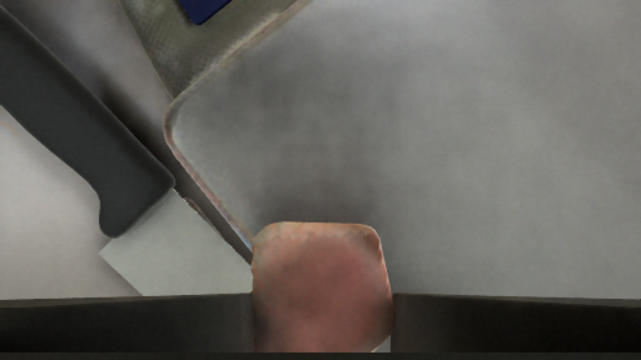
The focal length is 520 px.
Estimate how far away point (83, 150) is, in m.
0.213
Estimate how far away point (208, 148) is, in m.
0.125
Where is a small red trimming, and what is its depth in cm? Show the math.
Location: (312, 299)
Edge pixels: (252, 286), (390, 286)
Span in the image = 390 - 252 = 138 px
Real span ≈ 2.6 cm
Distance = focal length × real span / span in the image = 520 × 2.6 / 138 = 9.8 cm
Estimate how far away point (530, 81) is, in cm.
12.2
